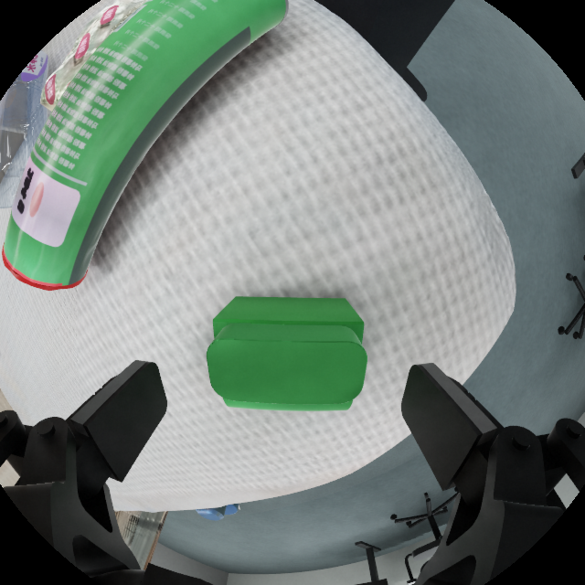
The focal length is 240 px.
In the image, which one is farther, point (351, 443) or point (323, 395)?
point (351, 443)

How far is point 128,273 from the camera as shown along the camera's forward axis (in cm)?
12.8

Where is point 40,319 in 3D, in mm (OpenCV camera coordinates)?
(-246, 26, 142)

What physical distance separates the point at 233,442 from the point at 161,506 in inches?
8.82

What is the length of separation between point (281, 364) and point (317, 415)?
9.3 centimetres

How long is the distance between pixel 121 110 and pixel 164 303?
10.9cm

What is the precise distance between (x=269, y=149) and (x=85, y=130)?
9.2cm

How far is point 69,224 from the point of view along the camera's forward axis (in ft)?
0.250

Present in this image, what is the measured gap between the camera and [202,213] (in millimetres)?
120

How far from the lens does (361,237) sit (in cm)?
12.2

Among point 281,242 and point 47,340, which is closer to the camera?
point 281,242

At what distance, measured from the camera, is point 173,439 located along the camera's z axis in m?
0.159

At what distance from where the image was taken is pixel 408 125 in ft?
0.347

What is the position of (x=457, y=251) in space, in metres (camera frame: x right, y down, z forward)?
(0.101, -0.025, 0.122)

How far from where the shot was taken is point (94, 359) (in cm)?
14.5

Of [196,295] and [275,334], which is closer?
[275,334]

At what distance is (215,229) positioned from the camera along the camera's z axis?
0.401 ft
